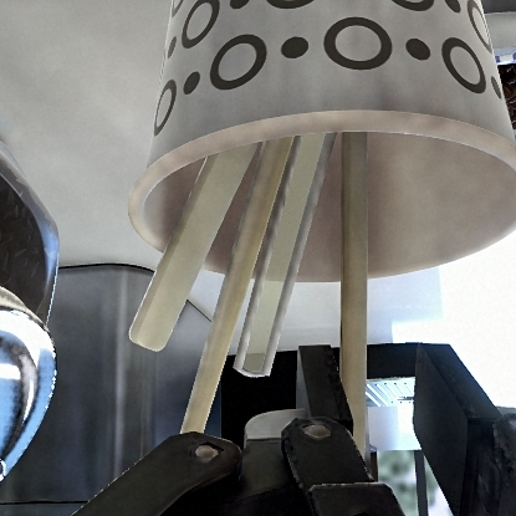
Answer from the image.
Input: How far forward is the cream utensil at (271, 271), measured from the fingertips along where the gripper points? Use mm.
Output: about 42 mm
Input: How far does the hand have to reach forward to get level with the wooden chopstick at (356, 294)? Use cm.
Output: about 4.0 cm
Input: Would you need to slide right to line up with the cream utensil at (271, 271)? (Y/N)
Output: N
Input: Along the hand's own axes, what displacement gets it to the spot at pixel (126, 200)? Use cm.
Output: left 8.9 cm, down 1.6 cm, forward 28.8 cm
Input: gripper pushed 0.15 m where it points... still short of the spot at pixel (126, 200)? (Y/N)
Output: Y
